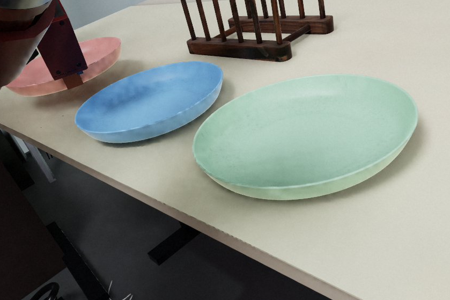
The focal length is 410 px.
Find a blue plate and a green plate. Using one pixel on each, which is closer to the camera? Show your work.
Blue plate: at (133, 116), depth ≈ 52.4 cm
Green plate: at (309, 123), depth ≈ 39.6 cm
Compare the depths: 39.6 < 52.4
Closer: green plate
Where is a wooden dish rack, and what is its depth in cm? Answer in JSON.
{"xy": [237, 22], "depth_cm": 58.8}
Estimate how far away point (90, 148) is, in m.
0.489
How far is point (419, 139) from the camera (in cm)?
34.0
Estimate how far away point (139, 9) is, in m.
1.167
